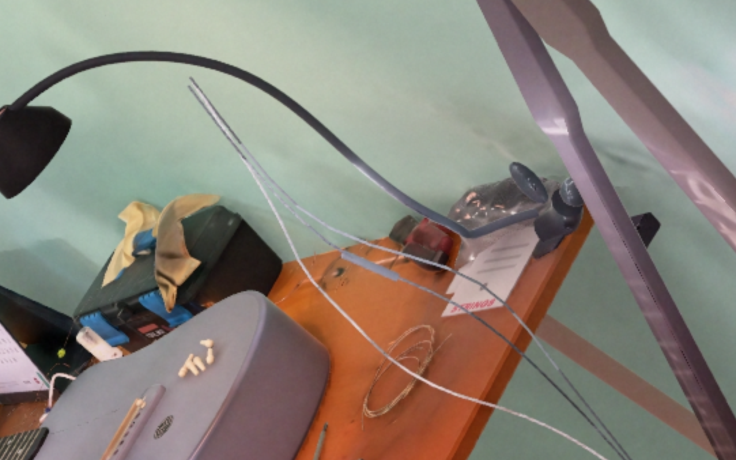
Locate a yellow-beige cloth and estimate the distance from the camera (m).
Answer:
[172, 229], 2.676 m

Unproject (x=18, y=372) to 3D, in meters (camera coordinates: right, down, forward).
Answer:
(-0.413, 0.168, 3.070)

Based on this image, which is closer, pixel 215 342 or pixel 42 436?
pixel 215 342

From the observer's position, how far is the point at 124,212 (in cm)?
283.2

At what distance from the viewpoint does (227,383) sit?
235.8 centimetres

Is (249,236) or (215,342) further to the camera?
(249,236)

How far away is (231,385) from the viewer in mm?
2346

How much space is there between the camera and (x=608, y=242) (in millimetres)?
1951

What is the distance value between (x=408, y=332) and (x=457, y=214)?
116mm

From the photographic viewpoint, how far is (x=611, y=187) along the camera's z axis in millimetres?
1927

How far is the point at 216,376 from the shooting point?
2.390 metres

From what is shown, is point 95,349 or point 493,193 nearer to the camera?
point 493,193

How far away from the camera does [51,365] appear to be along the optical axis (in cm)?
314.7

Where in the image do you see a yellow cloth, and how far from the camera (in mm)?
(142,223), 2798 mm

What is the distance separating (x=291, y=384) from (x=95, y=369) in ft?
1.158

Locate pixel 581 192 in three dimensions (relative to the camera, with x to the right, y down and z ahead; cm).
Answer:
(16.0, -2.8, 194.4)

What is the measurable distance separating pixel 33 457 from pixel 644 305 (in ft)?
2.908

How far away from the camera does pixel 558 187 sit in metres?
2.252

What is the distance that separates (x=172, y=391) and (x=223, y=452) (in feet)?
0.493
